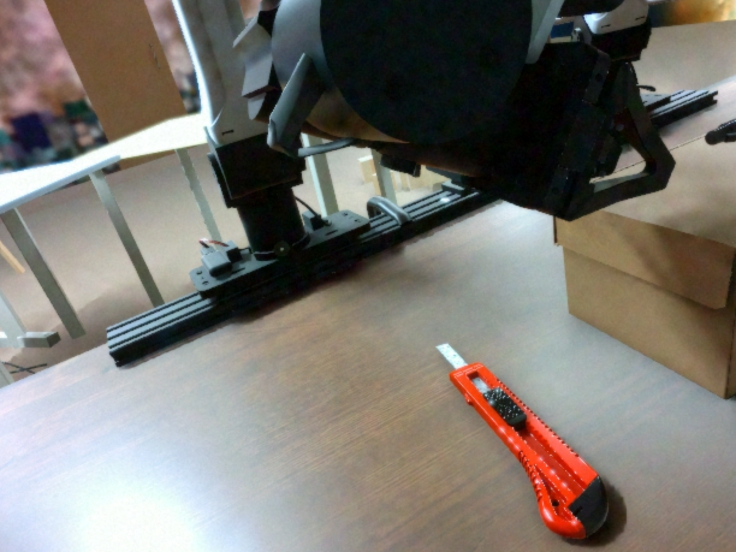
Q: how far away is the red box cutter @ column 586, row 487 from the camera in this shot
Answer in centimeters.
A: Roughly 26.9 cm.
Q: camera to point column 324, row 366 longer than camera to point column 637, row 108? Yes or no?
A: Yes
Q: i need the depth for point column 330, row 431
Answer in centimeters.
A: The camera is 36.5 cm from point column 330, row 431.
